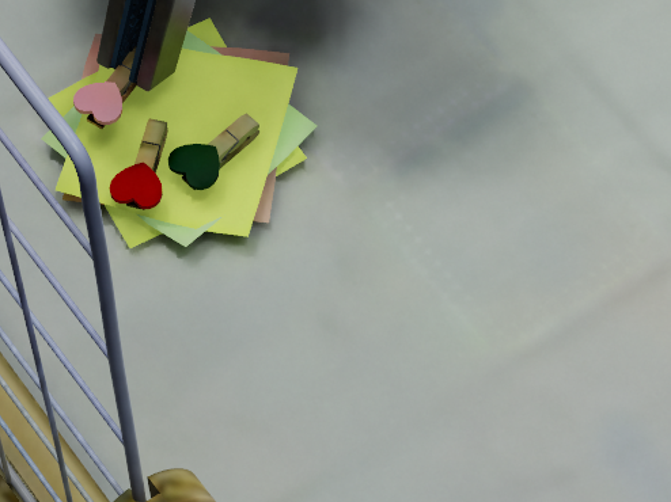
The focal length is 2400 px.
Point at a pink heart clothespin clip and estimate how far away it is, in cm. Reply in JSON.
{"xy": [103, 110], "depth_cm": 89.7}
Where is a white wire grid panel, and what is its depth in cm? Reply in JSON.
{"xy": [27, 86], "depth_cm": 49.7}
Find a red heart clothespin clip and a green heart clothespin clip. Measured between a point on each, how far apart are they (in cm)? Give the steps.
Red heart clothespin clip: at (146, 185), depth ≈ 89.7 cm
Green heart clothespin clip: at (204, 156), depth ≈ 90.4 cm
Difference across the image ≈ 2.4 cm
Depth difference = 90.4 − 89.7 = 0.7 cm
Total distance = √(difference across the image² + depth difference²) = √(2.4² + 0.7²) = 2.5 cm
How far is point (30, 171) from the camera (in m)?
0.55
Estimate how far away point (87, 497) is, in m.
0.73
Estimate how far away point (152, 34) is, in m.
0.89
